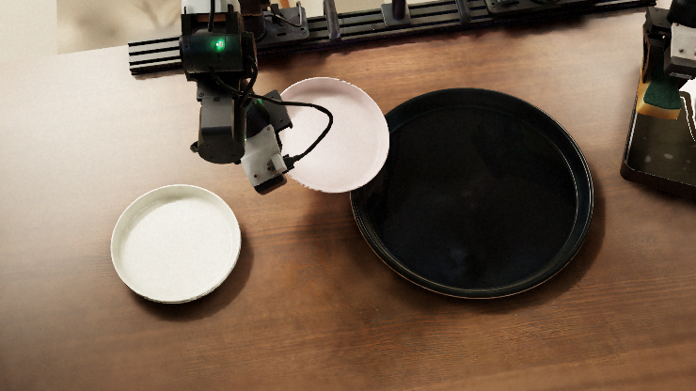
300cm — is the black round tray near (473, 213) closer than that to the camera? Yes
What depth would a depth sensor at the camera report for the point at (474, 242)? Around 120.1cm
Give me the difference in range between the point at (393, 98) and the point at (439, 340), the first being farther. Around 20.6cm
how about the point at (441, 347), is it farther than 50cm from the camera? Yes
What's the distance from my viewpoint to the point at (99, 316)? Around 115.5cm
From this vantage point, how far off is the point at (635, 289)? Around 116.5cm
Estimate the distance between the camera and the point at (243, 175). Around 126.8cm
